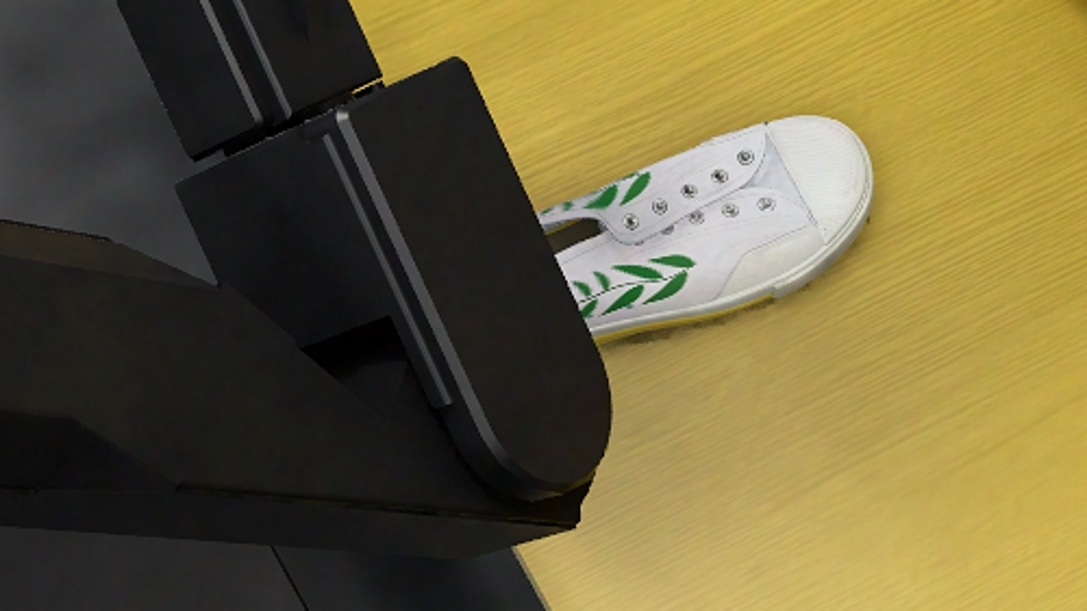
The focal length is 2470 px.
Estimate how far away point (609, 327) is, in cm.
129.4
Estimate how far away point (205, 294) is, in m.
0.840
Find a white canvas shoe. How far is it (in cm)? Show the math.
Pixel: (711, 238)
Opposite edges: (687, 150), (753, 304)
Apparent span = √((753 - 687)² + (304 - 150)²) = 168 px
Real span ≈ 9.0 cm
Depth = focal length · real span / apparent span = 2470 · 9.0 / 168 = 132.3 cm
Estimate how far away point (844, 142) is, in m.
1.331
